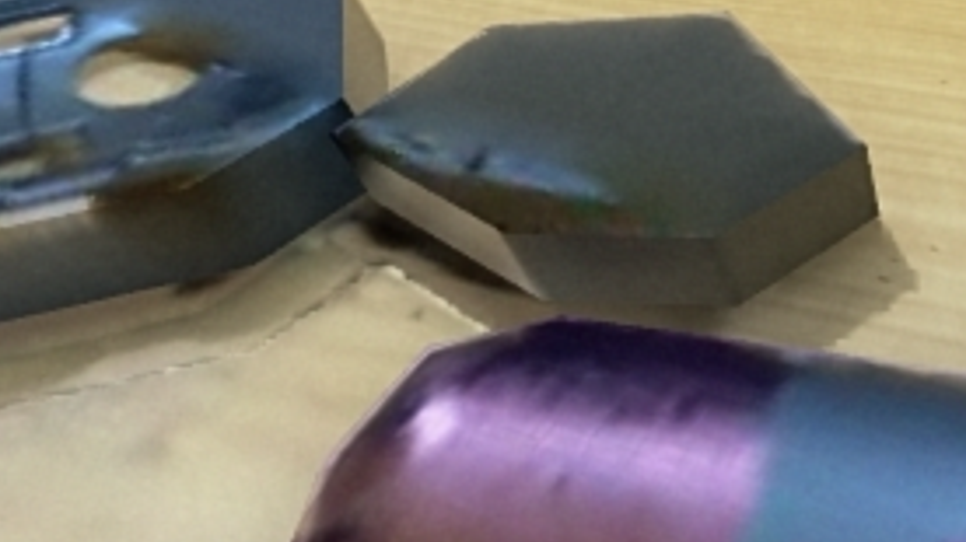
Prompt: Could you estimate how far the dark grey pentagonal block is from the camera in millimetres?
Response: 97 mm.

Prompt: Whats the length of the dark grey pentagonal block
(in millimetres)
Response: 45 mm.

